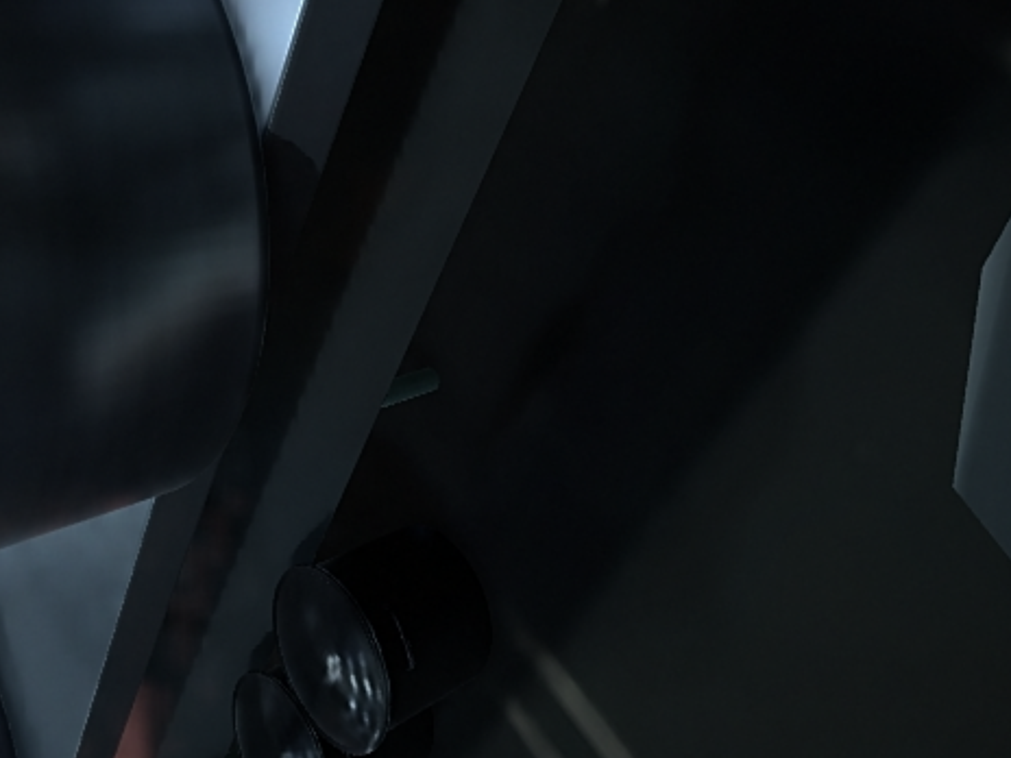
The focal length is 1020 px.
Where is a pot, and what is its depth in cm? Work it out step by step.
Pixel: (430, 624)
Edge pixels: (379, 536), (449, 692)
Size in pixels = √((449 − 379)² + (692 − 536)²) = 171 px
True size ≈ 25.6 cm
Depth = focal length × true size / size in pixels = 1020 × 25.6 / 171 = 152.7 cm
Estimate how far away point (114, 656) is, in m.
0.69
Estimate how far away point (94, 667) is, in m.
0.71
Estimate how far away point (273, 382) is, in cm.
126.3
